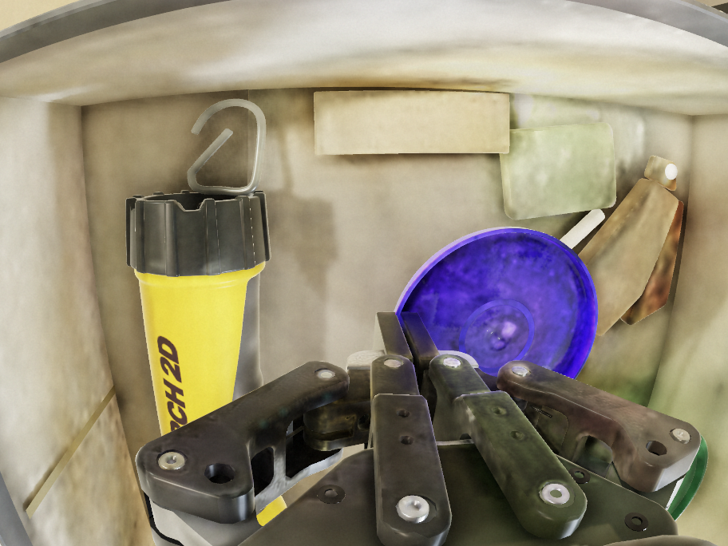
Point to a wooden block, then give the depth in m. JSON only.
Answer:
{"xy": [420, 128], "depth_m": 0.172}

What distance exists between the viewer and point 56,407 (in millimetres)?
150

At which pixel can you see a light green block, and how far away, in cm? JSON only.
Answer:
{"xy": [531, 177], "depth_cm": 18.8}

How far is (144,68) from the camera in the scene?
121mm

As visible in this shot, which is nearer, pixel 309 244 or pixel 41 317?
pixel 41 317

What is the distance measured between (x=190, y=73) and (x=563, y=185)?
15.8 cm

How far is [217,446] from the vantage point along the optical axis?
84 mm

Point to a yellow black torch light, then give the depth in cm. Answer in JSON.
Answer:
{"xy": [208, 231], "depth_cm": 14.0}

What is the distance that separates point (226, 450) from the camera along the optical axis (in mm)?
84

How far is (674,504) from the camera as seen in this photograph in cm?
18.8

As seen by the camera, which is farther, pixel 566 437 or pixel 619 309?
pixel 619 309

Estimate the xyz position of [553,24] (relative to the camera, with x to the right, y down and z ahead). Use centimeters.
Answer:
(5.2, -6.4, 10.5)

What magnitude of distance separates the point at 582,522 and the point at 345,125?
0.484 feet

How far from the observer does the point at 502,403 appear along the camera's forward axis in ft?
0.325

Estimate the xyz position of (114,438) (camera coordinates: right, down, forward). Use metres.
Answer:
(-0.123, 0.087, 0.204)

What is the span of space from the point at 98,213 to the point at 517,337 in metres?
0.184

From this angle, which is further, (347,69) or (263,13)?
(347,69)

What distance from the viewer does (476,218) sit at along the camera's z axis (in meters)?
0.201

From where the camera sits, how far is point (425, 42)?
0.125 metres

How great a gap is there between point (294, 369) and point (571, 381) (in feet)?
0.242
